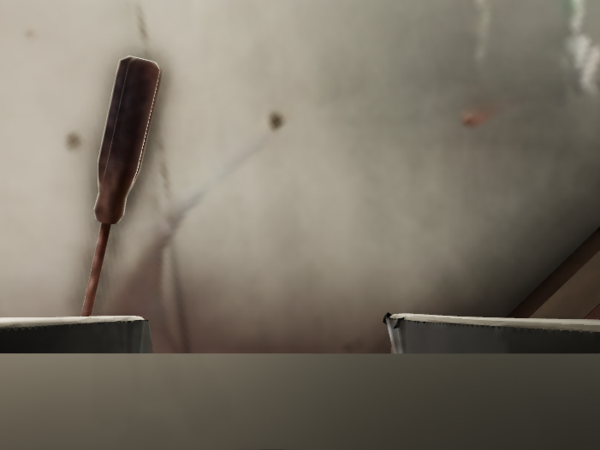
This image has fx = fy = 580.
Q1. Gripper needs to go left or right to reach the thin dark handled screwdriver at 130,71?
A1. left

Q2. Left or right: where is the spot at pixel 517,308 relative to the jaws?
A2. right

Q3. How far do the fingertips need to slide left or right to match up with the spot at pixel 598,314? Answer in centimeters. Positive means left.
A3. -6.4

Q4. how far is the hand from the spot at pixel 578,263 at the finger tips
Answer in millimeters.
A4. 135

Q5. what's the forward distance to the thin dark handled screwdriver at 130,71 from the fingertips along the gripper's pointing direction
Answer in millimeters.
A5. 89

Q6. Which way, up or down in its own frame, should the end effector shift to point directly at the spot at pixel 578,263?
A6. down

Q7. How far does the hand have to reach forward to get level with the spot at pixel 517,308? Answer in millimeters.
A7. 98

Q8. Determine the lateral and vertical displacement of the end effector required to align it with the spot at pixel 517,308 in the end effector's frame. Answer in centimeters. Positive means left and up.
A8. (-8.3, -2.9)

